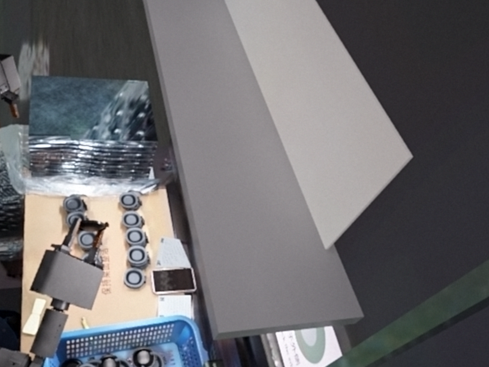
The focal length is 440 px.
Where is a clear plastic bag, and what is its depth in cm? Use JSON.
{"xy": [60, 186], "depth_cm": 148.1}
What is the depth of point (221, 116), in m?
0.918
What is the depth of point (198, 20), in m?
1.127
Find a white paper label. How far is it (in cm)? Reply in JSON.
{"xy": [173, 253], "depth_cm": 143.9}
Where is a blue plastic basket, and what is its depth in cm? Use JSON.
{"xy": [177, 341], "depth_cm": 124.7}
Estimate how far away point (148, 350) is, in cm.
122.3
